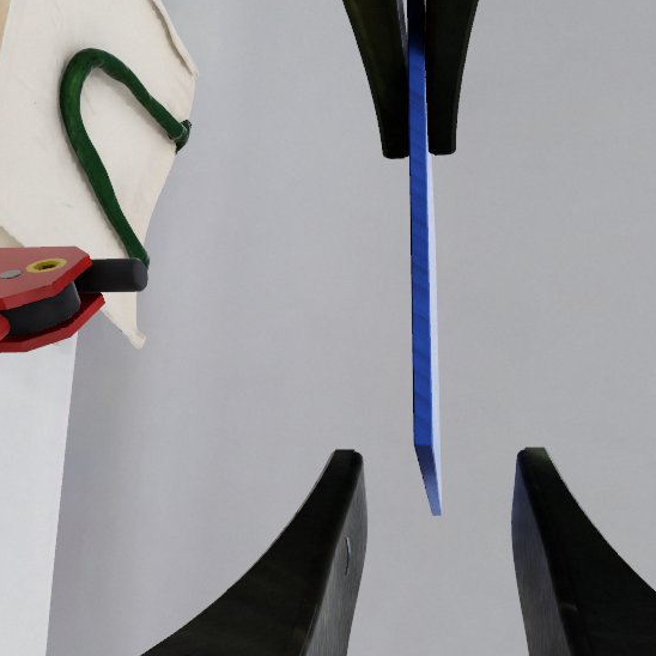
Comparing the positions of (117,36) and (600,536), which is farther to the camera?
(117,36)

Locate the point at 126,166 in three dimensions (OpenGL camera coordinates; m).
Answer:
(-0.168, 0.133, -0.655)

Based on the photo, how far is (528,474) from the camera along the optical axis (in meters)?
0.127

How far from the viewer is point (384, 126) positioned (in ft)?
0.532

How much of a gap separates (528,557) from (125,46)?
0.624 m

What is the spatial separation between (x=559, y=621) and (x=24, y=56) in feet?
1.727

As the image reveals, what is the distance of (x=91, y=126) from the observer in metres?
0.609

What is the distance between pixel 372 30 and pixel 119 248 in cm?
51.9

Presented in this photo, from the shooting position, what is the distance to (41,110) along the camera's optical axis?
21.21 inches

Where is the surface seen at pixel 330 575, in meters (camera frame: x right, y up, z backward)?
(0.001, -0.041, -0.109)

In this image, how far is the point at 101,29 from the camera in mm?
614

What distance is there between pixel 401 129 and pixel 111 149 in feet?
1.706

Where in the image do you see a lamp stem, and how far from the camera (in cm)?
(53, 285), 30.4 cm

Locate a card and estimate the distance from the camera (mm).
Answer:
[424,304], 133 mm

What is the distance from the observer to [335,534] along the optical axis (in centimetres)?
11.7

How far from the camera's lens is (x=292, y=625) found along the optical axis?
0.093m

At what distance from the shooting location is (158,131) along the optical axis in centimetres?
69.3
